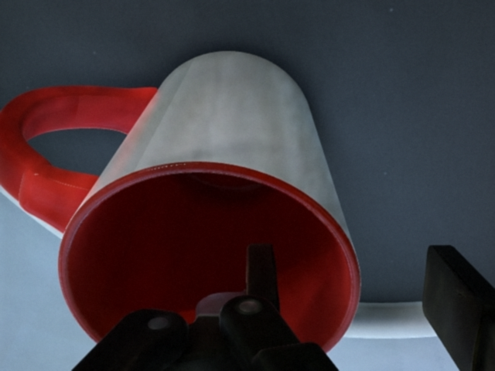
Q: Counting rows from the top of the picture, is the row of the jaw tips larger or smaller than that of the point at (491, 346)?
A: Smaller
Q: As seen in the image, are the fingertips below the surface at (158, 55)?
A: Yes
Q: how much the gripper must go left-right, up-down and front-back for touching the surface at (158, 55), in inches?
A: Left by 2.6 in, up by 2.3 in, forward by 3.8 in
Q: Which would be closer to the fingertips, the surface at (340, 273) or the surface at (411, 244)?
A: The surface at (340, 273)
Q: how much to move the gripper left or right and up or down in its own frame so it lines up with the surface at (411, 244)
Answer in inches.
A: Right by 2.2 in, down by 1.5 in
